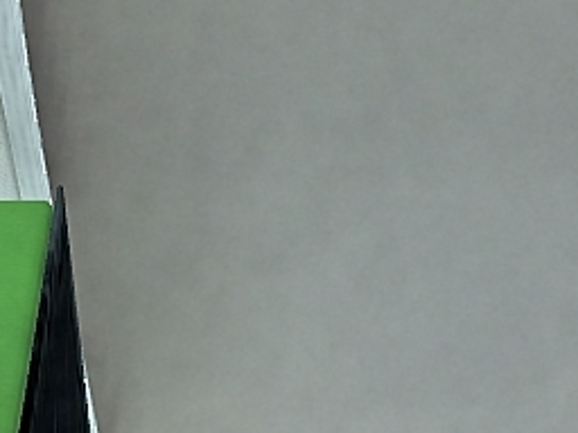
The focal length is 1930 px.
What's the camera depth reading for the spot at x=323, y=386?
18.4 inches

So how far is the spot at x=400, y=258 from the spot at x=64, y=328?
12.1 inches

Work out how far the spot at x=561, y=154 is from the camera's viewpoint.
16.1 inches

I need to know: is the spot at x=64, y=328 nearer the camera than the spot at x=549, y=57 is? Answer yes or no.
Yes

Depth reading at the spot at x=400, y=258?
17.1 inches

